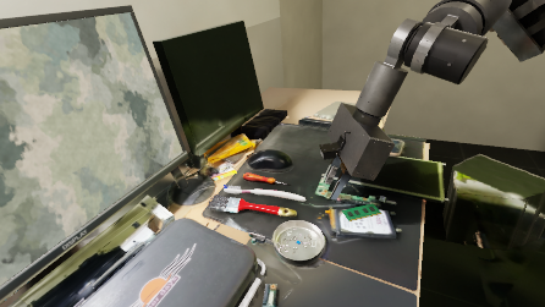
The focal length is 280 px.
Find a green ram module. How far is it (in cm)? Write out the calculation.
Location: (369, 210)
Edge pixels: (344, 216), (377, 208)
Apparent span = sqrt((377 - 344)**2 + (216 - 208)**2) = 34 px
True span ~ 6.7 cm
Depth = focal length * true span / apparent span = 280 * 6.7 / 34 = 55.2 cm
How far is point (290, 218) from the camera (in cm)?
56.3
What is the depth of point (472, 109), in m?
1.942
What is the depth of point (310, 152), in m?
0.778
